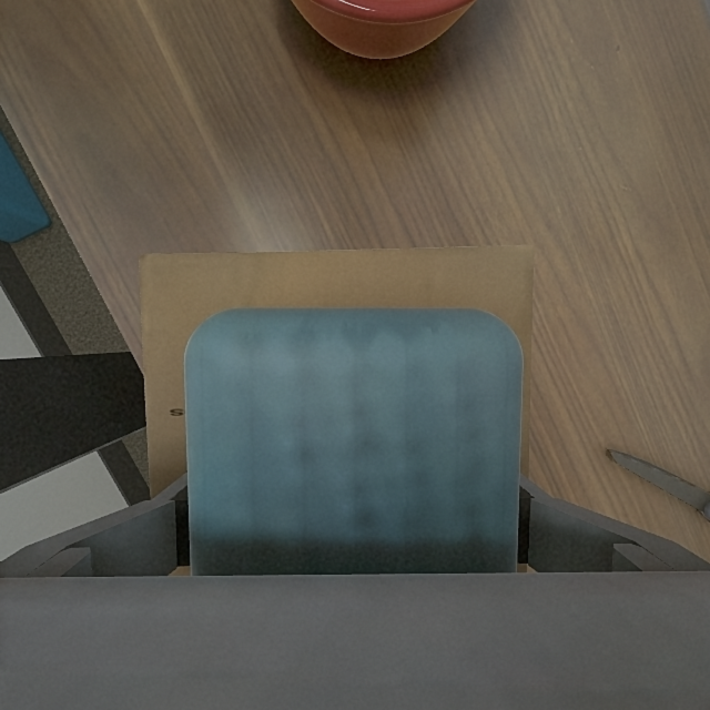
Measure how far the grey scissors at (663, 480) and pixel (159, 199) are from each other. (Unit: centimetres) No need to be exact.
Around 41 cm.
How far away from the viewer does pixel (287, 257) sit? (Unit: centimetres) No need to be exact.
Looks like 10 cm.
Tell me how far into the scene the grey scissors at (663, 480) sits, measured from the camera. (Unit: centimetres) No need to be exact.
Approximately 19 cm.
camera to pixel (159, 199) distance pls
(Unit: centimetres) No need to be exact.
I'd say 18 cm.
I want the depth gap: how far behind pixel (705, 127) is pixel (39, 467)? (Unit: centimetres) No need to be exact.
11 cm behind.
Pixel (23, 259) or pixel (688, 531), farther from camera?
Pixel (23, 259), by depth.
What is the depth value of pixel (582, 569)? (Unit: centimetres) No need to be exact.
6 cm, roughly.
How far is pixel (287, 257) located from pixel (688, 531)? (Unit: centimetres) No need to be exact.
Close to 35 cm.
